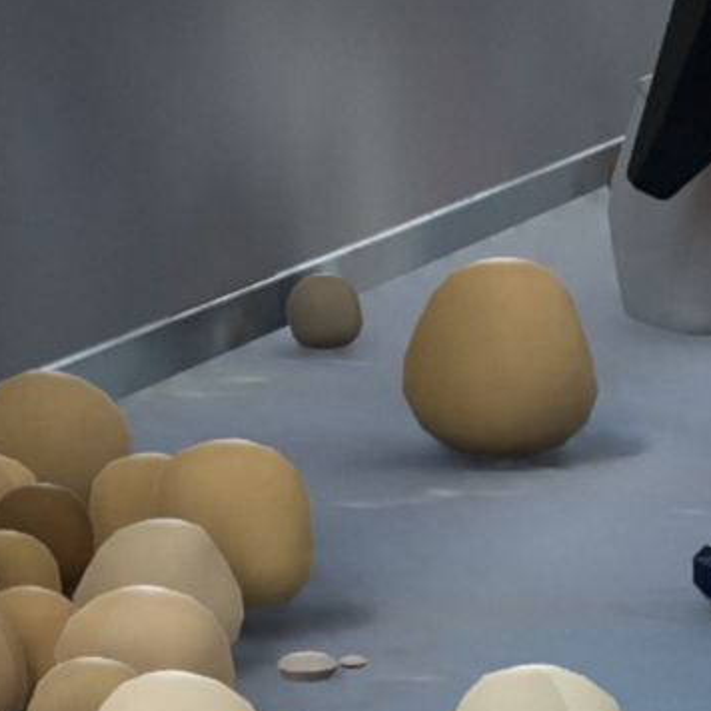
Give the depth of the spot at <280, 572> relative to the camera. Roughly 78.7 centimetres.
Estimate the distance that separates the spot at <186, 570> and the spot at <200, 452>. About 4.7 centimetres apart.
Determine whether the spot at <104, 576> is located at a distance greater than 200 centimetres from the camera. No.
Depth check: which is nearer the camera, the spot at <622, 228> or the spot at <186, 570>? It's the spot at <186, 570>.
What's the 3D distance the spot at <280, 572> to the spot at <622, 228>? Roughly 47.8 centimetres.
